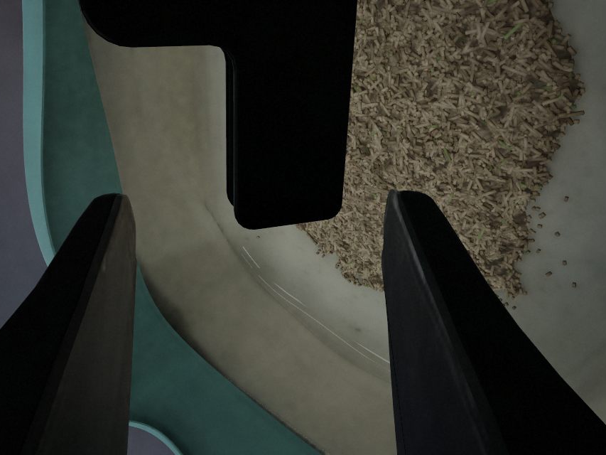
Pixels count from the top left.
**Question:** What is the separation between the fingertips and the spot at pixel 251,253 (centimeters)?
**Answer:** 38.1 centimeters

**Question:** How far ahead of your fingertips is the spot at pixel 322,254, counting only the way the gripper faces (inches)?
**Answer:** 9.7 inches

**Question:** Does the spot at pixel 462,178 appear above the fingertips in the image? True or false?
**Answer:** True

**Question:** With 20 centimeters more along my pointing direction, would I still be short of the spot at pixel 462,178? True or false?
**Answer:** False

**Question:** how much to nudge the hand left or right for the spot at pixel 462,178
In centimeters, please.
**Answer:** Right: 10.8 centimeters

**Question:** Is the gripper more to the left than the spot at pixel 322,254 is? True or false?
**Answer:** True

